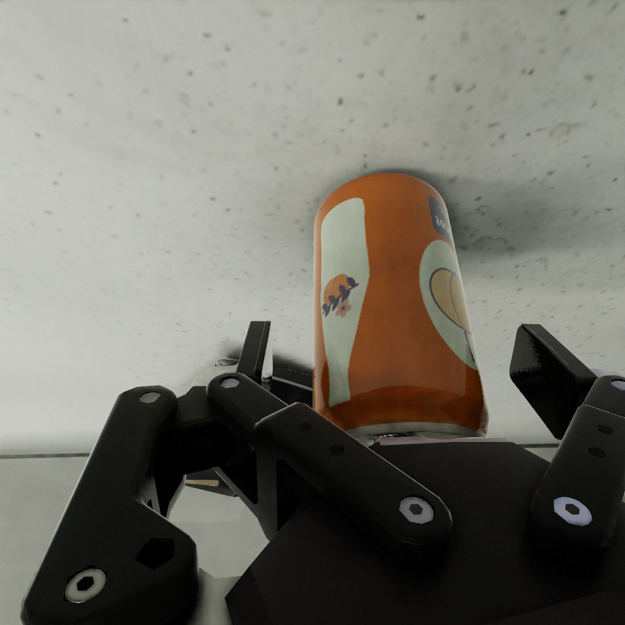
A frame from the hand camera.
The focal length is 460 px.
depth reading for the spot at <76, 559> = 3 inches.
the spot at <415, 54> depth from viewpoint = 6 inches.
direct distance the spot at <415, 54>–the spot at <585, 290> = 7 inches.
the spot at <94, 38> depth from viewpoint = 5 inches.
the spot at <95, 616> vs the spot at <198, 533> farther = The spot at <198, 533>.
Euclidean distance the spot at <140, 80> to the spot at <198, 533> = 18 inches.
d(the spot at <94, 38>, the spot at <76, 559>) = 6 inches.
